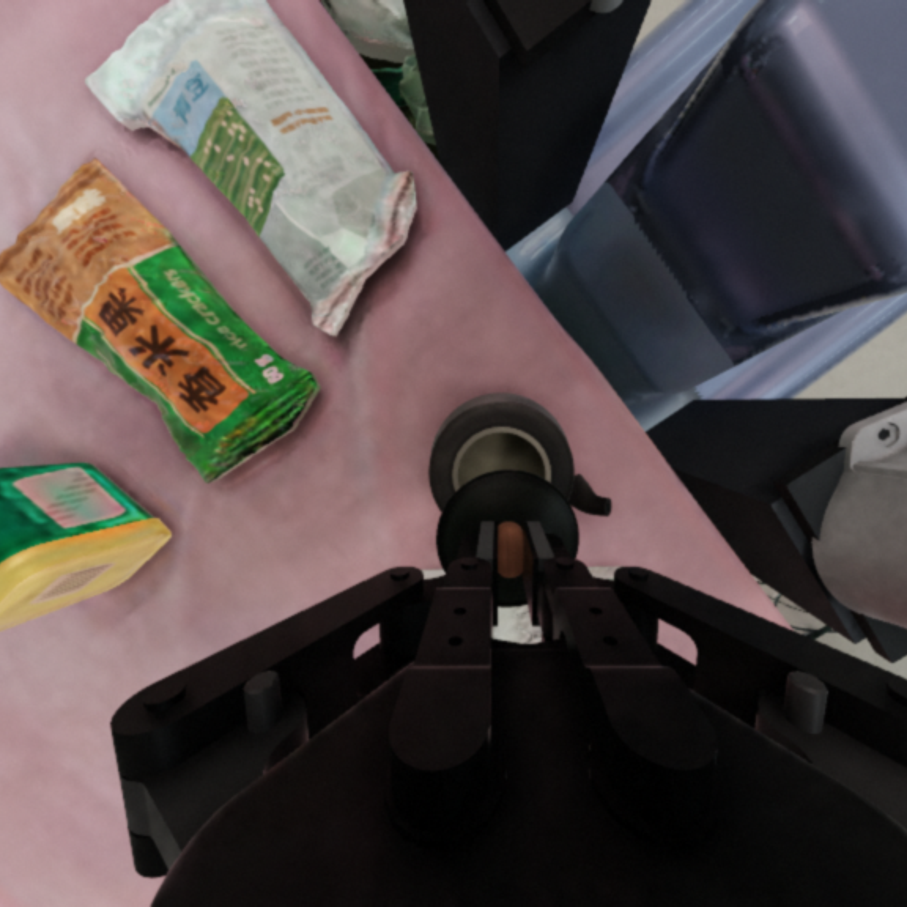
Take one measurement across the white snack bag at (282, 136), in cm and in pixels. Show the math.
Actual size: about 9.5 cm
Opposite edges: (223, 193), (332, 89)
Size in pixels = sqrt((332 - 223)^2 + (193 - 89)^2) = 151 px
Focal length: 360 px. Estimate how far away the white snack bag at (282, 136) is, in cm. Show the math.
Distance = focal length * actual size / size in pixels = 360 * 9.5 / 151 = 22.6 cm
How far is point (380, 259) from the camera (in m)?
0.235
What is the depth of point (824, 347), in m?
0.581
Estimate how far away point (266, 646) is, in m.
0.068
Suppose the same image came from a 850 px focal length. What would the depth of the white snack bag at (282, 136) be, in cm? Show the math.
Distance = focal length * actual size / size in pixels = 850 * 9.5 / 151 = 53.5 cm
